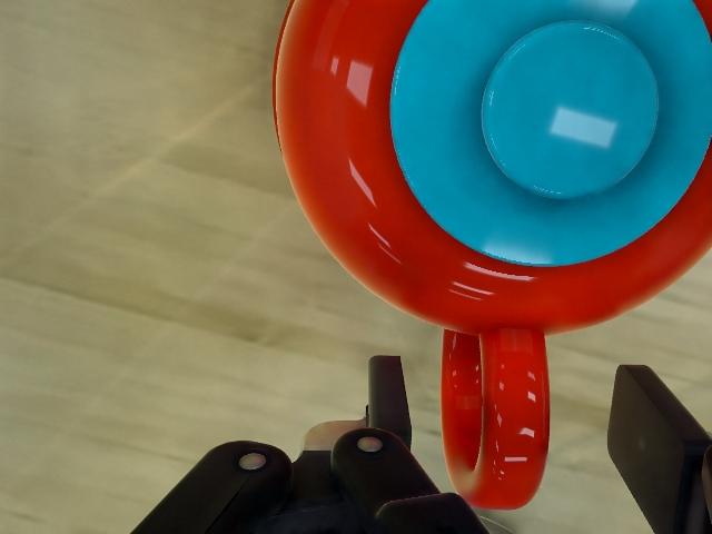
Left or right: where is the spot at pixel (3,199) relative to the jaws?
Left
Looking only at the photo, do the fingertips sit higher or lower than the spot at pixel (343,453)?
Higher
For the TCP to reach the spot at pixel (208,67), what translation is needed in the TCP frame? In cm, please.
Left 7.5 centimeters, then up 6.9 centimeters, then forward 6.6 centimeters
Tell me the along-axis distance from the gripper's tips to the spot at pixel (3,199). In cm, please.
6.4 centimeters
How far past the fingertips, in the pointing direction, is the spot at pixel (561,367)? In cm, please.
6.4 centimeters
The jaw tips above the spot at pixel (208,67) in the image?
No
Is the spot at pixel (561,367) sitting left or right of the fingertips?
Right
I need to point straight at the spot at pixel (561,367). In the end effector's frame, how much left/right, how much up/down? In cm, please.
Right 3.1 centimeters, then down 2.1 centimeters
